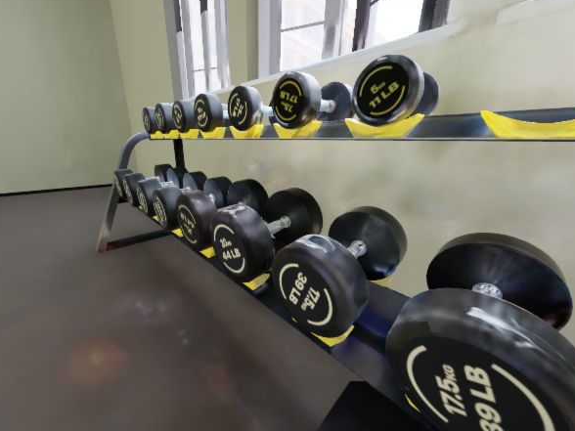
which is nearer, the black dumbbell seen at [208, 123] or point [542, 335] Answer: Point [542, 335].
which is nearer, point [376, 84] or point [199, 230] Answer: Point [376, 84].
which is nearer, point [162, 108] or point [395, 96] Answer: Point [395, 96].
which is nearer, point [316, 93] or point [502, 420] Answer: Point [502, 420].
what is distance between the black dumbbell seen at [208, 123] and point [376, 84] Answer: About 25.2 in.
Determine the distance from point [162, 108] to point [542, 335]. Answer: About 55.3 in.
